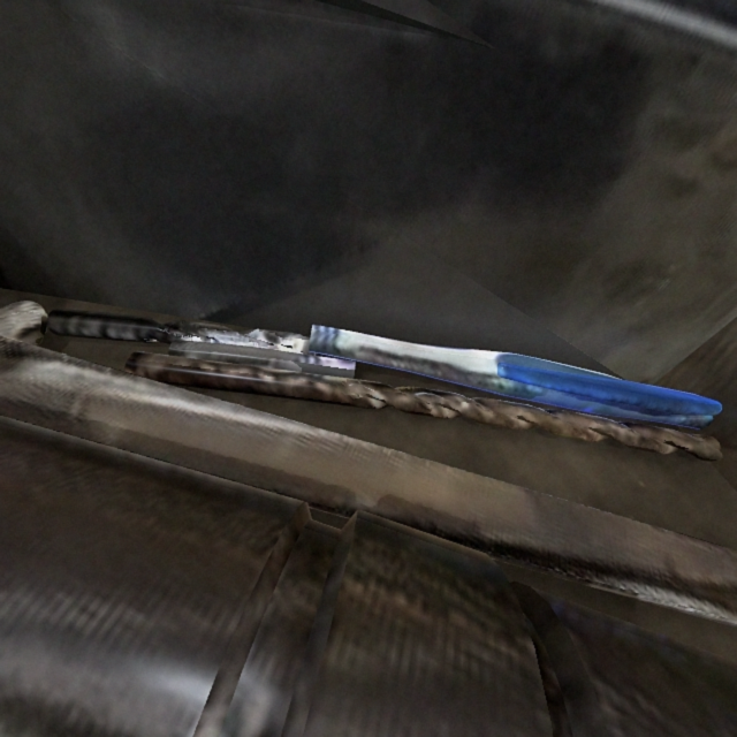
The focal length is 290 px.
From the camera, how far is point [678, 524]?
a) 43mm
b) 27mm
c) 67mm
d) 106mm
c) 67mm
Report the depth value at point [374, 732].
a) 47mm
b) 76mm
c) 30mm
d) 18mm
d) 18mm
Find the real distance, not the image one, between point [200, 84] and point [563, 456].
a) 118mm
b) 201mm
a) 118mm
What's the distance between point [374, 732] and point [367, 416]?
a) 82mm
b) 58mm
b) 58mm
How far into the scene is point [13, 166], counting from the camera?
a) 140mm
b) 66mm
b) 66mm
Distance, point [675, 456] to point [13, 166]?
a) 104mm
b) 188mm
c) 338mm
b) 188mm
